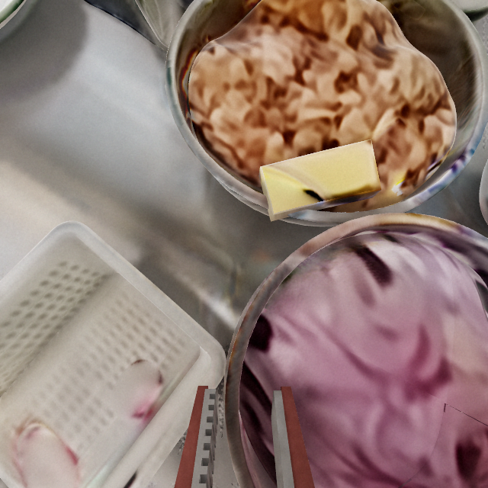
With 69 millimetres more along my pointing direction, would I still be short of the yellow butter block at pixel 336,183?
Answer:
yes
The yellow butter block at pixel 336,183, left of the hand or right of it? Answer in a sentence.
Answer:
With the gripper as reference, the yellow butter block at pixel 336,183 sits to the right.
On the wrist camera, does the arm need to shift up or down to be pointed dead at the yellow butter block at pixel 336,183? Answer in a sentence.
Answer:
To face the yellow butter block at pixel 336,183 head-on, the arm should shift in its camera frame up.
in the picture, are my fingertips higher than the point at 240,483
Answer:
Yes.
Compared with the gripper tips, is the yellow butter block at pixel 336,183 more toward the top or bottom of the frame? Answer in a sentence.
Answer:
The yellow butter block at pixel 336,183 is nearer the top of the frame than the gripper tips.
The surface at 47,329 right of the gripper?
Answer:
no
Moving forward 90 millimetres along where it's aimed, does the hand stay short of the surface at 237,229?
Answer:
yes
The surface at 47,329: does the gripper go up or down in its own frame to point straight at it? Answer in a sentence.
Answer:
To aim directly at the surface at 47,329, the end effector must shift, in its own frame, down.
